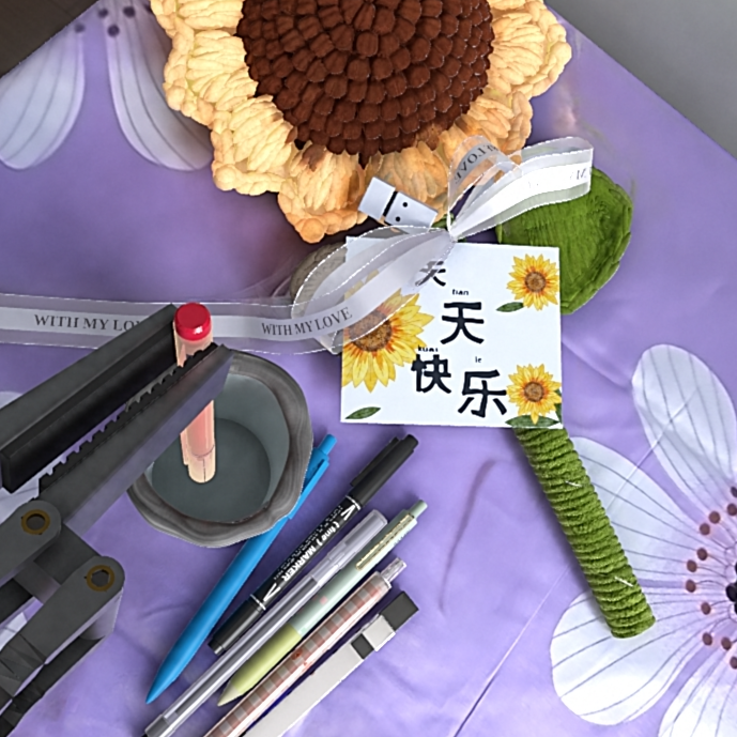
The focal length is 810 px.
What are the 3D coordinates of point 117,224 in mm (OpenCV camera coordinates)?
(-130, -75, 417)

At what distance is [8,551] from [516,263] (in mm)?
300

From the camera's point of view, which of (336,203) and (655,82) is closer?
(336,203)

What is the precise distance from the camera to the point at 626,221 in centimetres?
45.4

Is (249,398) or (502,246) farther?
(502,246)

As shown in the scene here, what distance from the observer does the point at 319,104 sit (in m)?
0.393

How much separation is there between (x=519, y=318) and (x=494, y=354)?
2.3 centimetres

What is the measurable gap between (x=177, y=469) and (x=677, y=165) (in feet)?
1.146

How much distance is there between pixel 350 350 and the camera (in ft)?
1.300

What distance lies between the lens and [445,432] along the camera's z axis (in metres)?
0.422

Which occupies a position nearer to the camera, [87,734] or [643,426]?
[87,734]

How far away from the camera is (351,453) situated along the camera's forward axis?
0.409 meters

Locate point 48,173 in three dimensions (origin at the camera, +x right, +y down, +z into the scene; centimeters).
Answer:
(-16.6, -10.1, 41.7)

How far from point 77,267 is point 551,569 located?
0.286 metres

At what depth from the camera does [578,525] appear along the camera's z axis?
15.71 inches

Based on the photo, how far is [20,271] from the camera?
40.1 centimetres

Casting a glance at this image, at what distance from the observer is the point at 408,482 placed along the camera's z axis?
411 mm

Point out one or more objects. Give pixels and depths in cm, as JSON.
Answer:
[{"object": "translucent grey pen", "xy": [256, 633], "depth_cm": 36.9}, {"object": "red gel pen", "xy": [190, 331], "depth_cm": 21.6}, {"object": "knitted sunflower", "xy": [351, 86], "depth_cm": 38.7}, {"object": "blue pen", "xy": [256, 550], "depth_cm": 37.9}, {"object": "pink checked pen", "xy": [300, 665], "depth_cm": 36.9}, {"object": "black marker pen", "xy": [336, 522], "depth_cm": 38.8}]
